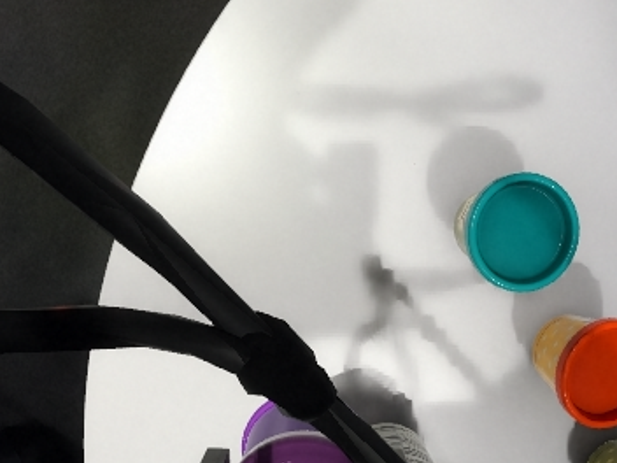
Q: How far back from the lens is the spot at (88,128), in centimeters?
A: 103.0 centimeters
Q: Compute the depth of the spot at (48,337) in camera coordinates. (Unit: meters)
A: 0.066 meters
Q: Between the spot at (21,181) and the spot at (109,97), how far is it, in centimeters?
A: 21.3 centimeters
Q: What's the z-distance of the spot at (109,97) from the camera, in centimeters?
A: 102.8 centimeters
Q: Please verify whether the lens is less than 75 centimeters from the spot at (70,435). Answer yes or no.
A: No
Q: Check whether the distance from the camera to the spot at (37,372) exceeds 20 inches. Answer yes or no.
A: Yes
